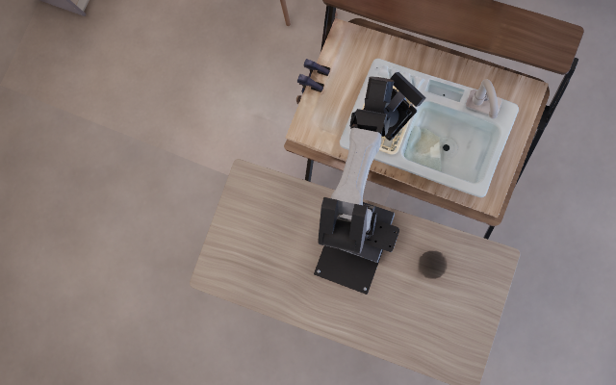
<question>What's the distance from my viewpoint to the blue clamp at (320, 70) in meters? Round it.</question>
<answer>around 1.7 meters</answer>
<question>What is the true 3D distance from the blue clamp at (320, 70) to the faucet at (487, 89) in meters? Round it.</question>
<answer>around 0.5 meters</answer>
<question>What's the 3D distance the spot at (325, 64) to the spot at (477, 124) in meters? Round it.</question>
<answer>around 0.5 meters</answer>
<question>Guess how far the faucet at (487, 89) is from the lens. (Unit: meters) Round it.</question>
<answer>around 1.4 meters</answer>
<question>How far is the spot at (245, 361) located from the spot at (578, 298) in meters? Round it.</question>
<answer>around 1.3 meters</answer>
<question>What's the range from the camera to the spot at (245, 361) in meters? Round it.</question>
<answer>around 2.4 meters</answer>
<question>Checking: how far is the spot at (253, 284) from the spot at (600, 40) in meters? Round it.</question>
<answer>around 1.7 meters</answer>
